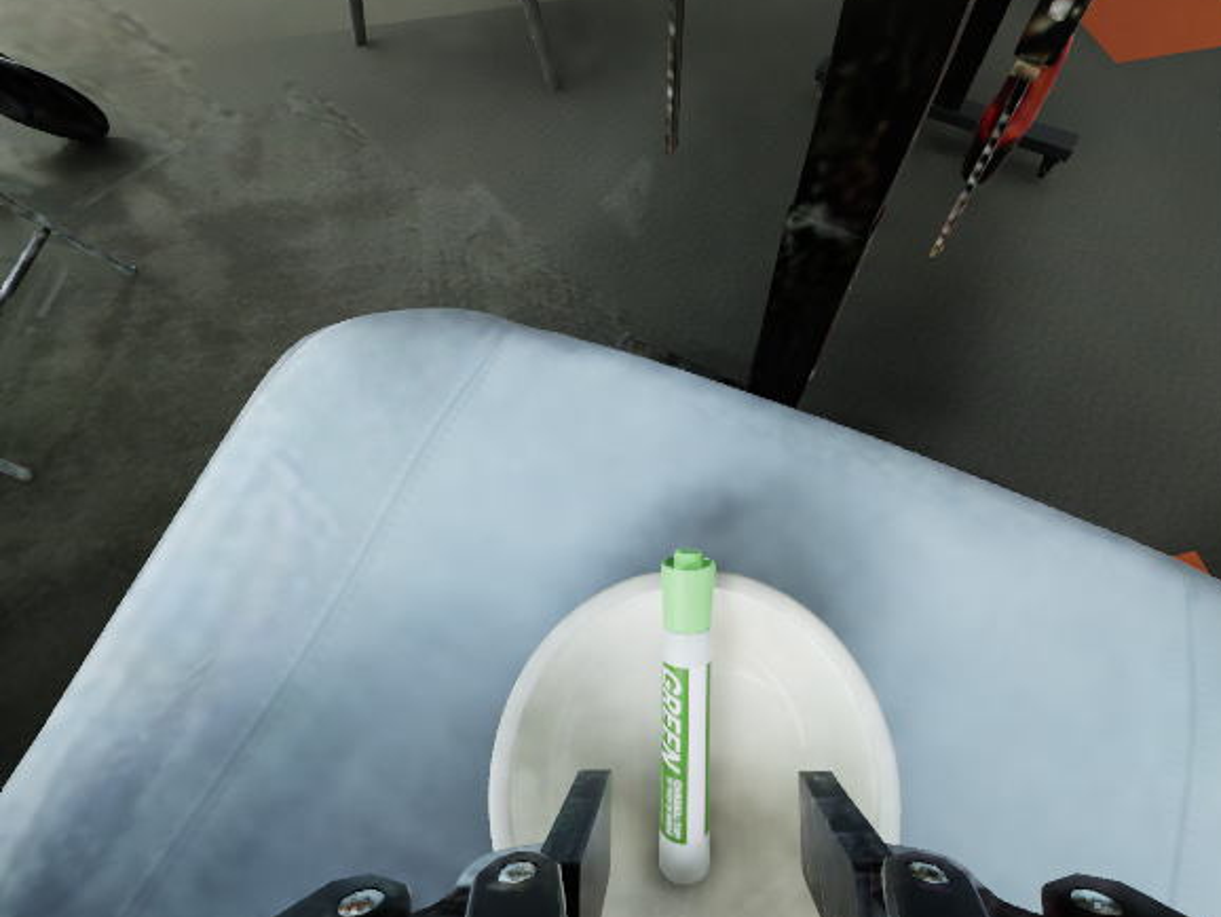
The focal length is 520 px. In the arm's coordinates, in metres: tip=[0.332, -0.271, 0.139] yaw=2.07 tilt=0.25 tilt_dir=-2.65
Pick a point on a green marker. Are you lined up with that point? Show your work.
Green marker: at (689, 694)
Spot straight below the gripper: (693, 772)
Error right in the image ≈ -0.002 m
Error up in the image ≈ 0.025 m
Image right, in the arm's axes = (cos(yaw), sin(yaw)) = (cos(2.07), sin(2.07)) = (-0.479, 0.878)
Image up, in the arm's axes = (-sin(yaw), cos(yaw)) = (-0.878, -0.479)
Move = error right × image right + error up × image up = -0.002 × (-0.479, 0.878) + 0.025 × (-0.878, -0.479) = (-0.021, -0.014) m
New position = tip + move = (0.332, -0.271) + (-0.021, -0.014) = (0.311, -0.285) m
Length of the move = √((-0.021)² + (-0.014)²) = 0.025 m
Lined up (within 0.02 m)? 0.025 ≥ 0.02, so no
